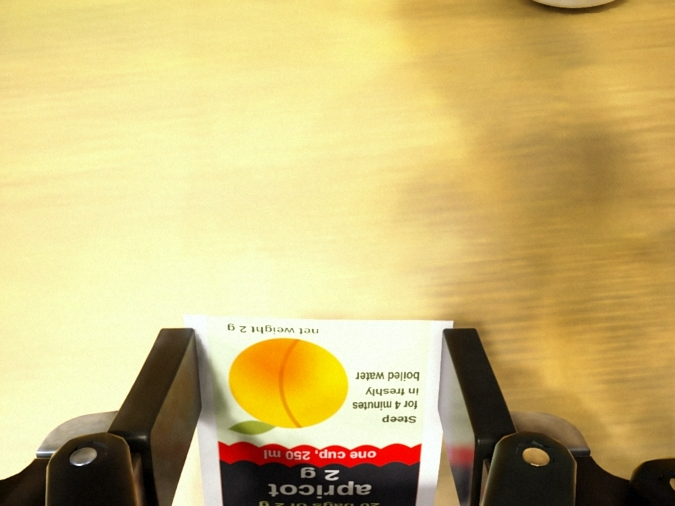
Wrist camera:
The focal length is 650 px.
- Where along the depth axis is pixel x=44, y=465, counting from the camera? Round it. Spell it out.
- ten centimetres
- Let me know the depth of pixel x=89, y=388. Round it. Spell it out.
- twenty-three centimetres
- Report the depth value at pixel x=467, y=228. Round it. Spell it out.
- twenty-three centimetres
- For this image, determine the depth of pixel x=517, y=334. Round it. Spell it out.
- twenty-two centimetres
